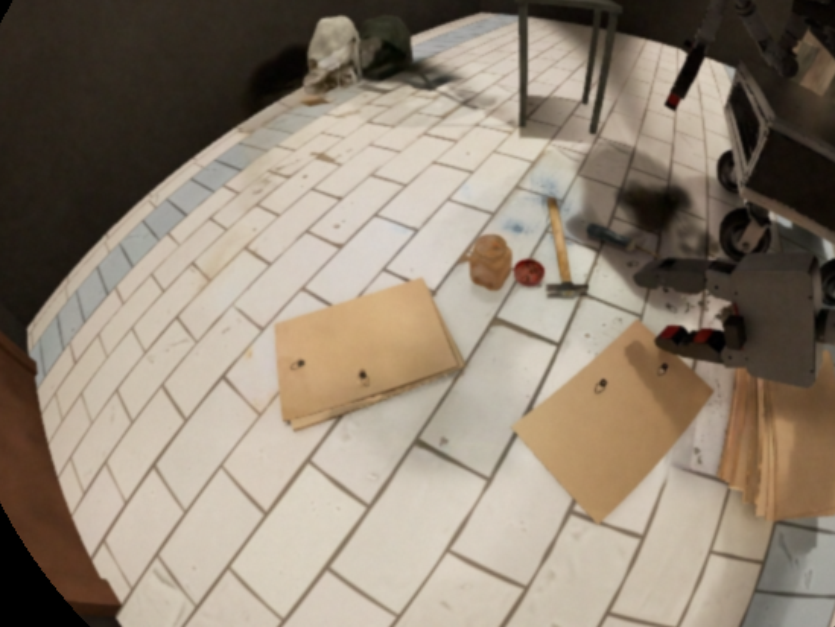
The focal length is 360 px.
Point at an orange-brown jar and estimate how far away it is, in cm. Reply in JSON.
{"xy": [487, 274], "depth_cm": 67.1}
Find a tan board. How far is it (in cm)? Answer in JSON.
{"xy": [346, 362], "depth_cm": 60.2}
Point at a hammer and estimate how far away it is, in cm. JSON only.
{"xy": [563, 262], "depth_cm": 72.3}
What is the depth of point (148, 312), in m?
0.700
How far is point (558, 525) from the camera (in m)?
0.416
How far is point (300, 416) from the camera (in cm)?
53.4
